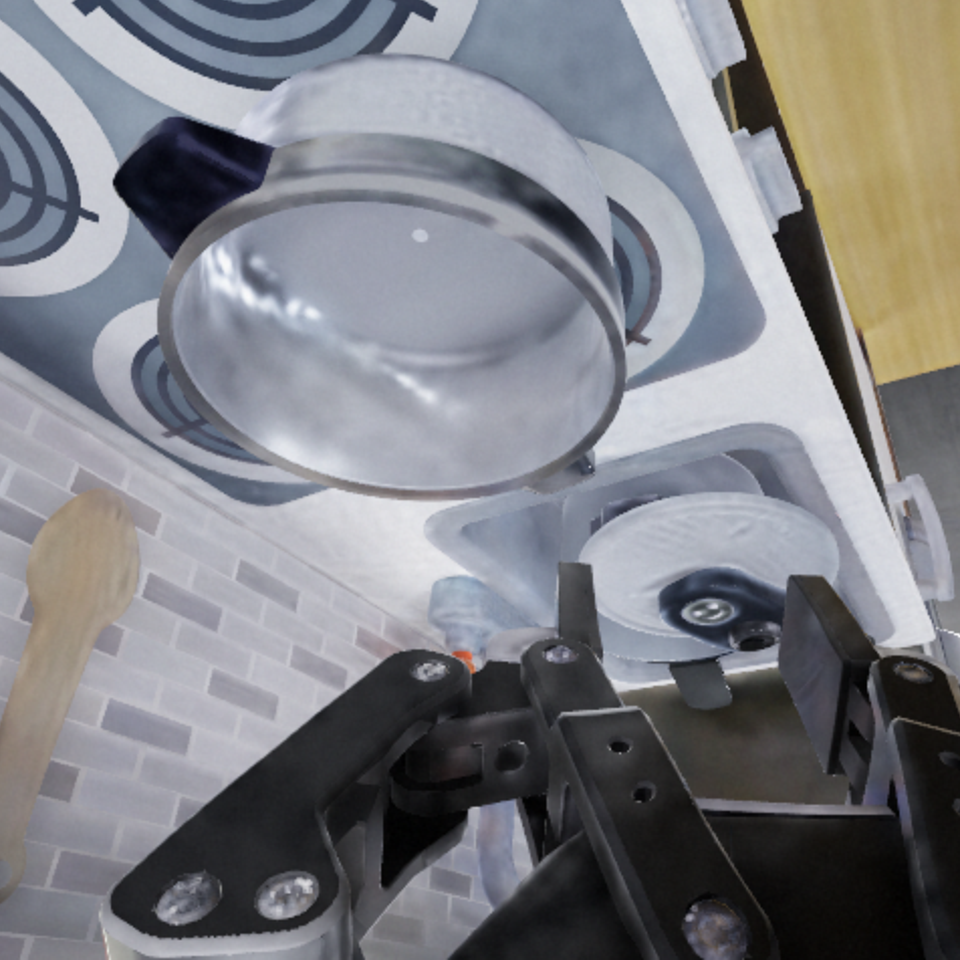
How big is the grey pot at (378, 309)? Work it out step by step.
Physical size ≈ 12.3 cm
Edges: (164, 358), (610, 227)
Size in the image = √((610 - 164)² + (358 - 227)²) = 465 px
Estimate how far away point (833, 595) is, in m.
0.156
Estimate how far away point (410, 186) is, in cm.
17.5
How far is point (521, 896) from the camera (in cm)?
8.3
